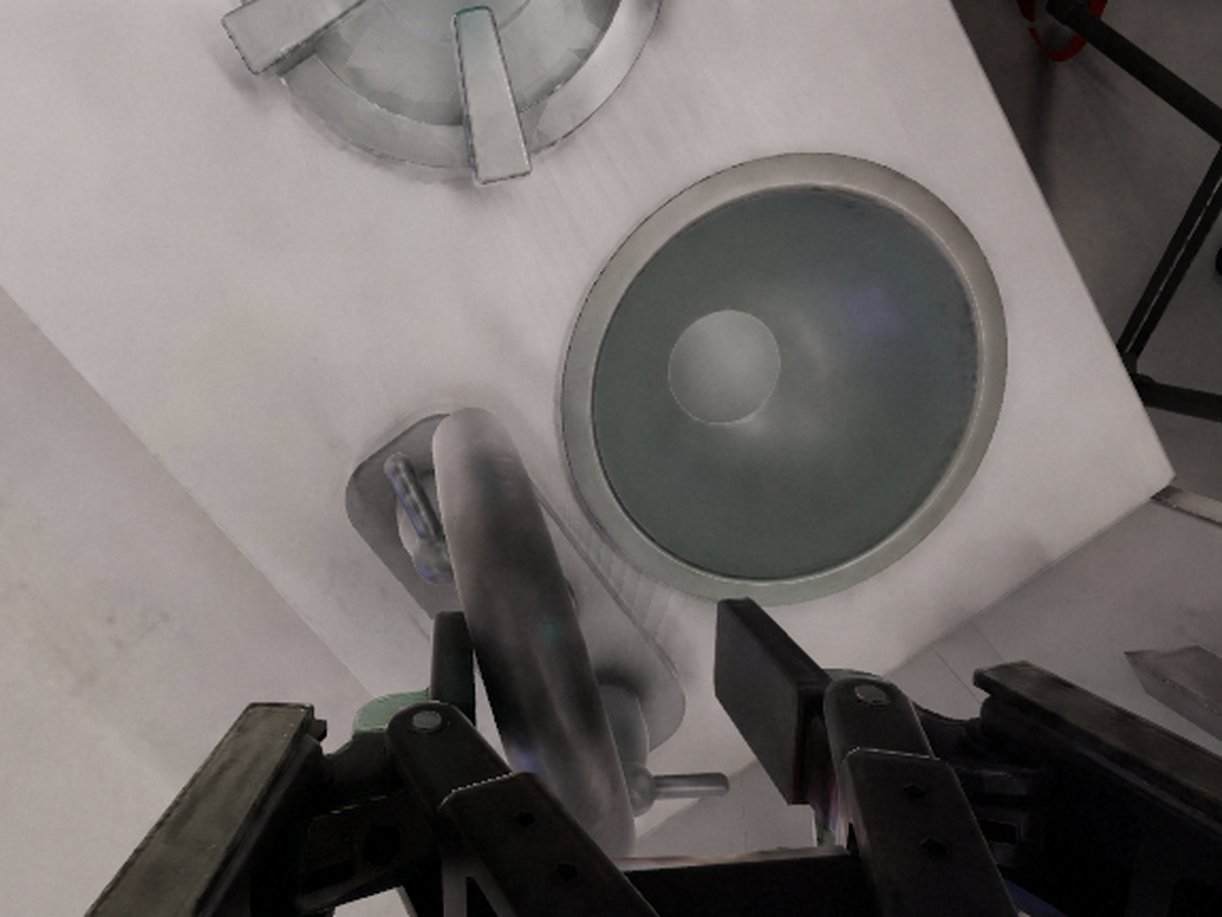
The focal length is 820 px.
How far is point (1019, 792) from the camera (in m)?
0.113
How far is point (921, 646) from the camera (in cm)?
33.1
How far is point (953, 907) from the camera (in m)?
0.076
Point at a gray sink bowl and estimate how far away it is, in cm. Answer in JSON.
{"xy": [862, 342], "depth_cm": 34.0}
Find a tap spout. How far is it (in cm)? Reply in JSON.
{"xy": [550, 710], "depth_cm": 13.6}
